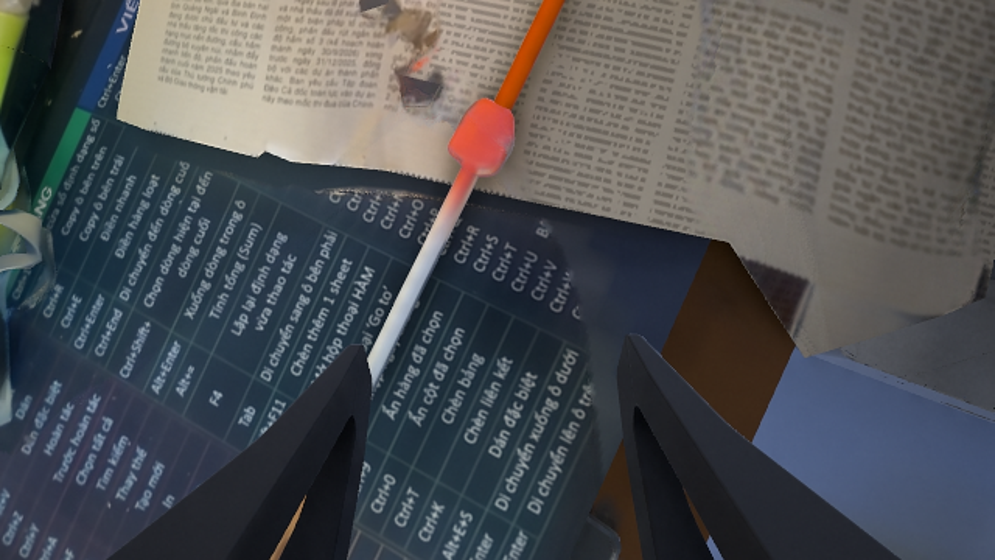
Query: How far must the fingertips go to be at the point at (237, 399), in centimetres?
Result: Around 17.3 centimetres.
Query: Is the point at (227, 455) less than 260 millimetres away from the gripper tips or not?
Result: Yes.
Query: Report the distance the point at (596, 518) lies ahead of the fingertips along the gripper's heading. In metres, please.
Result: Around 0.020 metres.
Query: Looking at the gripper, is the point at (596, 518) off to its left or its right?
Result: Right.
